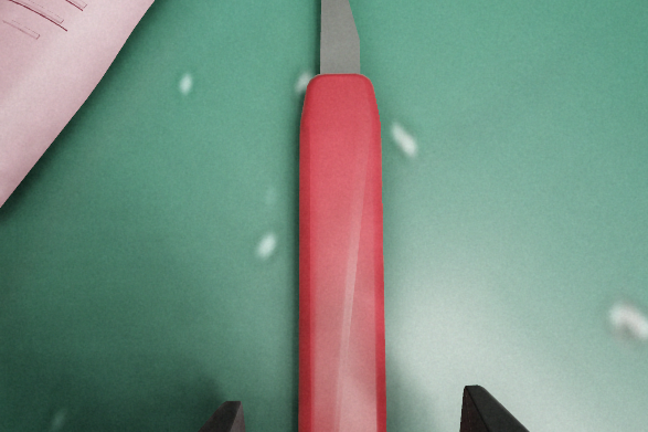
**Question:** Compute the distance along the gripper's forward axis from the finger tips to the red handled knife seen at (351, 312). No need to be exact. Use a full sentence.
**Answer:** Projected onto the approach axis, the distance from the fingertips to the red handled knife seen at (351, 312) comes to 2 cm.

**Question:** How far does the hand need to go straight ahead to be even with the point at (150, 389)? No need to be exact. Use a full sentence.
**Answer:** The remaining forward travel before the fingers are even with the point at (150, 389) is 2 cm.

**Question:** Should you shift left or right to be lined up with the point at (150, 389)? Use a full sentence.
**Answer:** In the photo, the point at (150, 389) is found to the left of the gripper.

